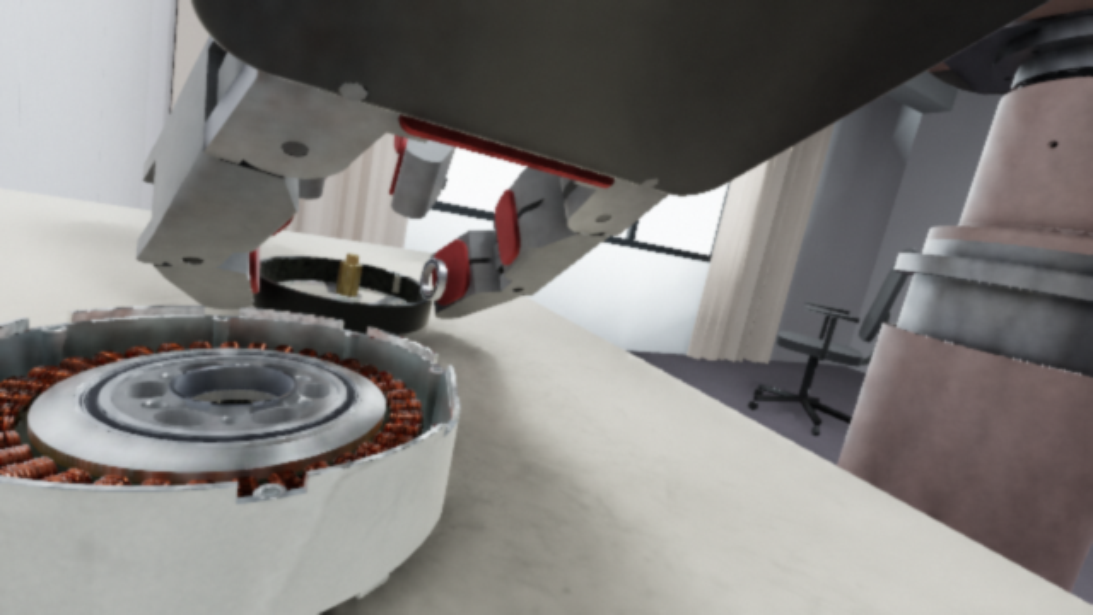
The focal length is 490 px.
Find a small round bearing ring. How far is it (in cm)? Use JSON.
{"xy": [426, 270], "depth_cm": 25.1}
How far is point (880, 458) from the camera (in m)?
0.378
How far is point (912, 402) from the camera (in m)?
0.361
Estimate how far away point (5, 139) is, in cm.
109.7
